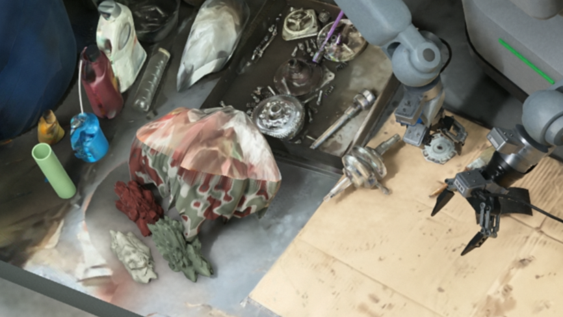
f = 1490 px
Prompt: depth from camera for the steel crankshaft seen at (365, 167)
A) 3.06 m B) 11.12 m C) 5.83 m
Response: A

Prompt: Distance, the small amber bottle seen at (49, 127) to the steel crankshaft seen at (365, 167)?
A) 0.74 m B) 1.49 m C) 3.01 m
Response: A

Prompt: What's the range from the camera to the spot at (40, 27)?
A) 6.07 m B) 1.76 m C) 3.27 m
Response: C

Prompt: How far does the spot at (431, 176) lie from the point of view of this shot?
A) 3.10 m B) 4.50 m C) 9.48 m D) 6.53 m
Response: A

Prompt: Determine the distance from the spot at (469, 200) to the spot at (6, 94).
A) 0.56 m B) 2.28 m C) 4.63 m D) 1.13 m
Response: D

